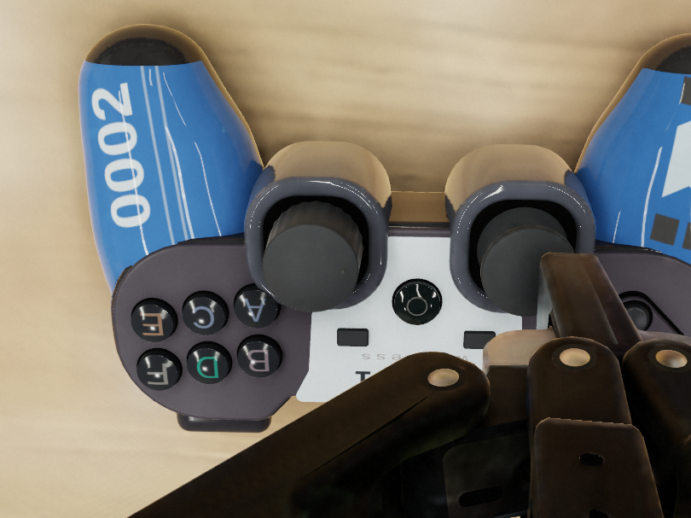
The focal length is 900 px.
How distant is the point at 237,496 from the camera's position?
9.5 cm

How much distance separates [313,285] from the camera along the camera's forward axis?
0.583ft

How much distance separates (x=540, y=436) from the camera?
0.320 feet

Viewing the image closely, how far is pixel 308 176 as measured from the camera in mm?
185

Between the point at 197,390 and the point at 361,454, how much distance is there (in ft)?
0.367

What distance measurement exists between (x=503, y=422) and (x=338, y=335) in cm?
8.6

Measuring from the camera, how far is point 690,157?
0.189 meters

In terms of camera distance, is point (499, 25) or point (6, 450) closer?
point (499, 25)

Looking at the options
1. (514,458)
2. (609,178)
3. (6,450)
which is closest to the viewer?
(514,458)

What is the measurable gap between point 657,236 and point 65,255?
15.0 cm

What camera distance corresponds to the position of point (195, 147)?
0.196m

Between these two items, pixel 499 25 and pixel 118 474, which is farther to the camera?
pixel 118 474

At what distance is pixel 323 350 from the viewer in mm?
201

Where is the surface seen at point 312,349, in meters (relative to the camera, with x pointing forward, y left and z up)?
(0.201, 0.007, -0.020)

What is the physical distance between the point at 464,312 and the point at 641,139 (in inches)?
2.09

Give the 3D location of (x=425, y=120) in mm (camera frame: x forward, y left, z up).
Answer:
(221, -20, 34)

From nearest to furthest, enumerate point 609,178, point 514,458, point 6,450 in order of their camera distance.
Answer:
1. point 514,458
2. point 609,178
3. point 6,450

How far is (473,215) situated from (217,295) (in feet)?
0.191

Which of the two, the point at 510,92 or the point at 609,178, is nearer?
the point at 609,178

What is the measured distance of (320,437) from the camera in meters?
0.104

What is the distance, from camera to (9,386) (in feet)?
0.852

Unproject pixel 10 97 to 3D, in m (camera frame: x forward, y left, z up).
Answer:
(0.225, 0.082, 0.039)
